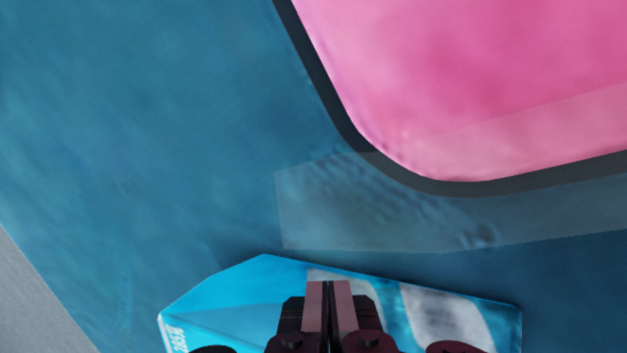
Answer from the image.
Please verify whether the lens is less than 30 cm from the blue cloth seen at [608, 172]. yes
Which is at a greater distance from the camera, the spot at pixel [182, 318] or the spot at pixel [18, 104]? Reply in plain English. Seen from the camera, of the spot at pixel [182, 318] and the spot at pixel [18, 104] the further one is the spot at pixel [18, 104].
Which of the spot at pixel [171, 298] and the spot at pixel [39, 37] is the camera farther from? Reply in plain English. Of the pair the spot at pixel [171, 298] and the spot at pixel [39, 37], the one farther out is the spot at pixel [171, 298].
